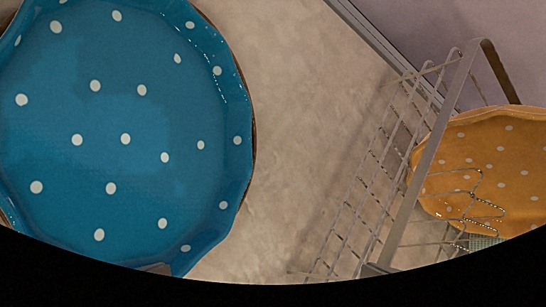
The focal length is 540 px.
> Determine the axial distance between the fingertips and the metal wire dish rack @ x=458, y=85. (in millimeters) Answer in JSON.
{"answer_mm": 328}
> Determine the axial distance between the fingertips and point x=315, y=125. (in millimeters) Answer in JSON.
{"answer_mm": 338}
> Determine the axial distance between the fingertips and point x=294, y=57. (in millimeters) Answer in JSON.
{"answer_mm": 360}
